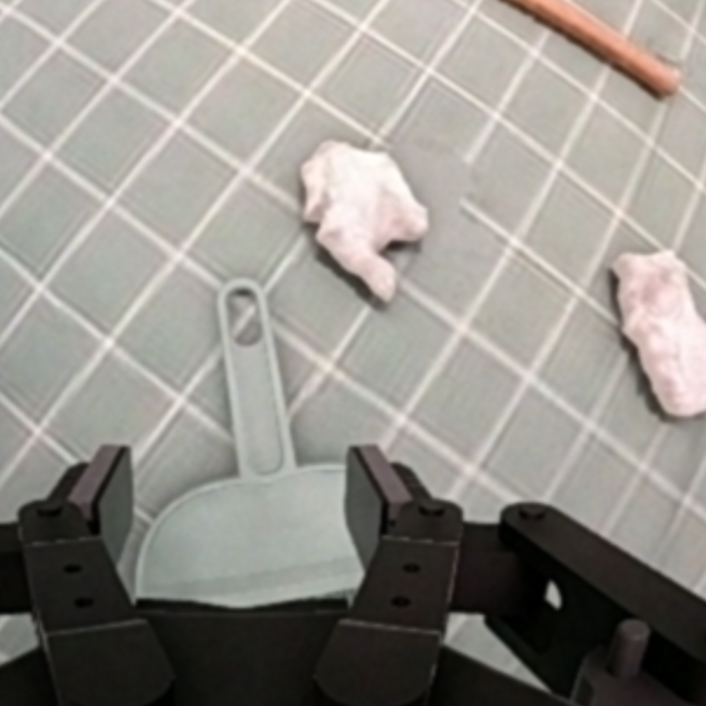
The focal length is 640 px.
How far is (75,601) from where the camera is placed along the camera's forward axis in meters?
0.073

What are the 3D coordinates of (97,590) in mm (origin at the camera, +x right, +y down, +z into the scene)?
(-32, 33, 76)

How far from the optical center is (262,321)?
25.4cm

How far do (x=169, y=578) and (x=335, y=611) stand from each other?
0.583 feet

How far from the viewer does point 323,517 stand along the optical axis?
254 mm

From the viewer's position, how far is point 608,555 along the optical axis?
0.326ft

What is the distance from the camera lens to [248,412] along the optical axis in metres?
0.254

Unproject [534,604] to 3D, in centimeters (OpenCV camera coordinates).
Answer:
(3.6, 4.8, 11.4)

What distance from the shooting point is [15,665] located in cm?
6.6

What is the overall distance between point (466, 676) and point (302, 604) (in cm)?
2.8

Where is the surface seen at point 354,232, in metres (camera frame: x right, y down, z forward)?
(0.001, -0.047, 0.246)

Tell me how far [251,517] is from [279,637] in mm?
174

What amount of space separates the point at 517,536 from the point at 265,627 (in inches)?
1.94

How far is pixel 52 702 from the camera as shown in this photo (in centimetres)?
6.1

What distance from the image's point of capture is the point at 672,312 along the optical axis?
265 millimetres

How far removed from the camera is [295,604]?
9.0 cm
